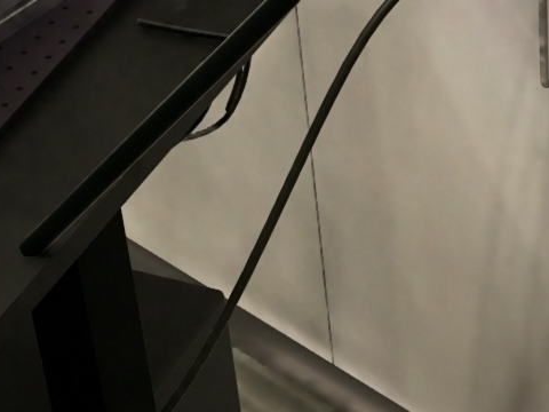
- I need to know: is point (336, 349) nearer the camera than point (305, 151) is? Return a boolean.
- False
- nearer the camera? point (45, 77) or point (341, 125)
- Point (45, 77)
- Less than 10 feet between the lens and point (357, 84)? Return a boolean.
- True
